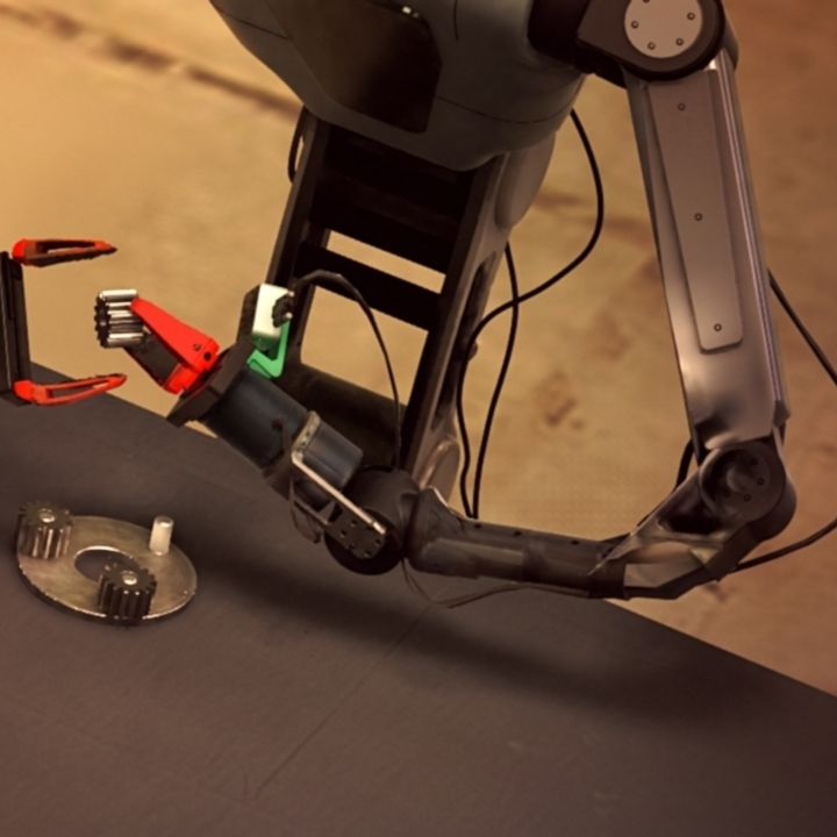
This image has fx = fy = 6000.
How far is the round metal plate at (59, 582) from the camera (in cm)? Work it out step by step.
True span ≈ 13.9 cm
Opposite edges: (17, 571), (195, 571)
Apparent span = 195 - 17 = 178 px
Distance = focal length · true span / apparent span = 6000 · 13.9 / 178 = 468.5 cm
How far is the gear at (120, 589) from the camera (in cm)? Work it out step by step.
True span ≈ 4.2 cm
Opposite edges: (98, 585), (154, 597)
Apparent span = √((154 - 98)² + (597 - 585)²) = 57 px
Distance = focal length · true span / apparent span = 6000 · 4.2 / 57 = 442.1 cm
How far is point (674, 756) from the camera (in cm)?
444.6
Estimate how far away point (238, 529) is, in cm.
460.9
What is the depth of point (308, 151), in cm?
492.1
